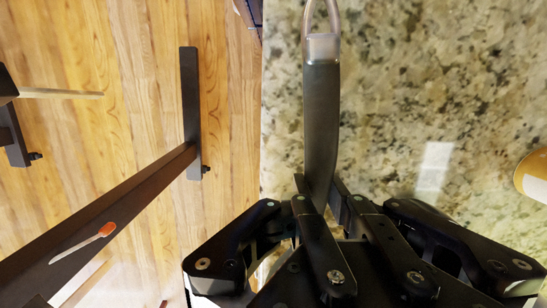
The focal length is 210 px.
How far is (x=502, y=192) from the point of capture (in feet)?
0.628

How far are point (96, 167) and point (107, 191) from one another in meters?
0.145

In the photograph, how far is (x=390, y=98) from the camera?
166mm

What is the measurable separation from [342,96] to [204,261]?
0.144 meters

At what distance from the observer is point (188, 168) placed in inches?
43.47

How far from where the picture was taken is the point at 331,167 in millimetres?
147

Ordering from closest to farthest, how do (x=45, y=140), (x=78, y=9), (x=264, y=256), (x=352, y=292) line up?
(x=352, y=292) < (x=264, y=256) < (x=78, y=9) < (x=45, y=140)

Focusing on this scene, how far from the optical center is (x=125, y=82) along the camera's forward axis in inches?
40.63

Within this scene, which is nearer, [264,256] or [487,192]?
[264,256]

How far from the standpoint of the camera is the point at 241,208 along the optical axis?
4.096 ft

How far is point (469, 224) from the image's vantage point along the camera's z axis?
20.2 centimetres

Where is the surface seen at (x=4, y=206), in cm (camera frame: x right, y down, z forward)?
(-156.9, 30.7, 124.8)

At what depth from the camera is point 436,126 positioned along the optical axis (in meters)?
0.173

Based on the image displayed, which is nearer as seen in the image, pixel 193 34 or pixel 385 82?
pixel 385 82

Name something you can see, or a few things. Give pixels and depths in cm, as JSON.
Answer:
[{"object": "black spatula", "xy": [313, 88], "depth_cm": 13.2}]

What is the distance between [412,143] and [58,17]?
4.740 feet

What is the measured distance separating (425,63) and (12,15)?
158.7 cm

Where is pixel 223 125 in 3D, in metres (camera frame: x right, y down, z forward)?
(-0.259, -0.144, 1.097)
